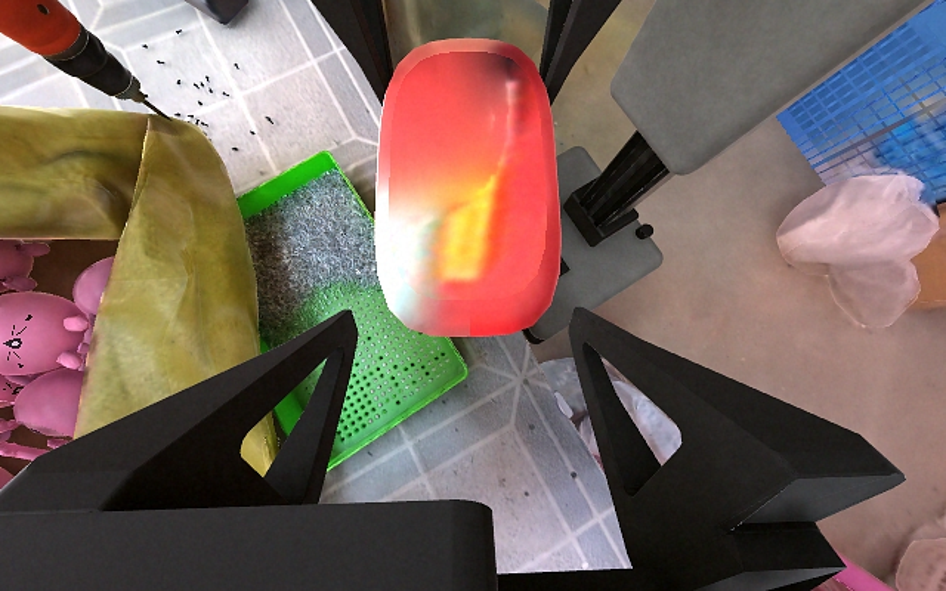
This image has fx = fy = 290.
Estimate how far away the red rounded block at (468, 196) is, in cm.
14.2
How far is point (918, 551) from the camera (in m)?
0.838
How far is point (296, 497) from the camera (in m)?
0.084
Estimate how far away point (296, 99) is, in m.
0.316
